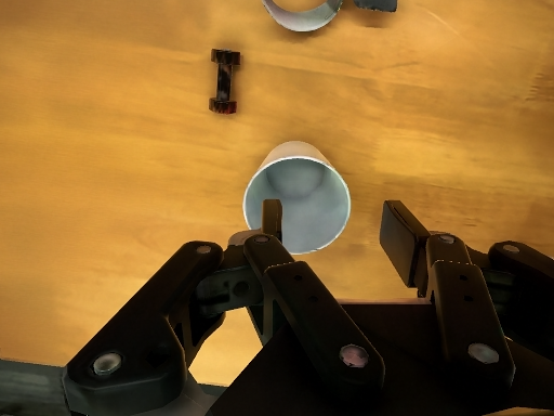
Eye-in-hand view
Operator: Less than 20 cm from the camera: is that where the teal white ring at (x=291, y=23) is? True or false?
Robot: False
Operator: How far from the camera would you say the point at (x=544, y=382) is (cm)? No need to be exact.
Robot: 8 cm
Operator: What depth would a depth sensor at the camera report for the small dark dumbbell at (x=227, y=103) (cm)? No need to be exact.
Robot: 30 cm
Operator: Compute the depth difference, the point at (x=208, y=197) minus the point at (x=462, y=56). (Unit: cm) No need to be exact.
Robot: 6 cm
